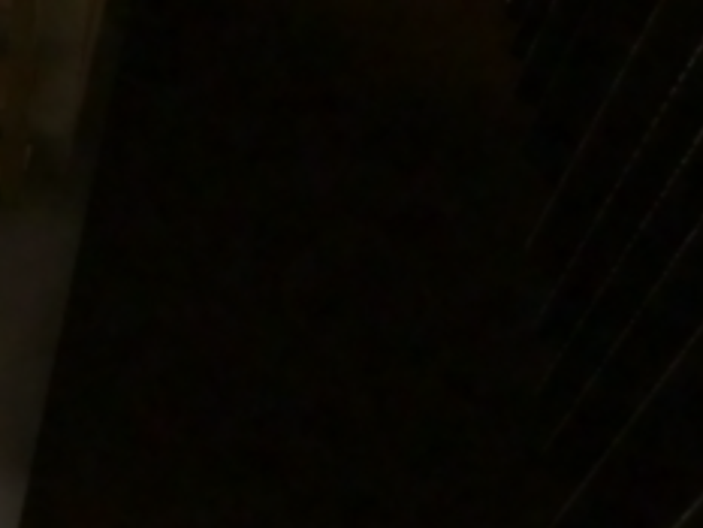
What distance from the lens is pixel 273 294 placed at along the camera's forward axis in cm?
185.5

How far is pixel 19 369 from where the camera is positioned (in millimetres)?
1696

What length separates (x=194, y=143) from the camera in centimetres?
199.5

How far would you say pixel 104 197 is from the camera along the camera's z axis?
1891mm

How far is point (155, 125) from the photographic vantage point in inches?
78.72

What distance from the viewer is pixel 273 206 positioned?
1954 mm

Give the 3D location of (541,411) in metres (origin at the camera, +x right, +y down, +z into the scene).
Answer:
(0.264, 0.204, 1.839)

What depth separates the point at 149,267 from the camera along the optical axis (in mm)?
1834

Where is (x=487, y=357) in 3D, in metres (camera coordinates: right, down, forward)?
(0.192, 0.131, 1.875)

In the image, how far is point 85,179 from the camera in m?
1.911

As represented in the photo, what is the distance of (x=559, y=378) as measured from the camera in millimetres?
1795

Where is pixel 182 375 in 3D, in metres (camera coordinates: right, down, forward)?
(-0.219, 0.144, 1.739)
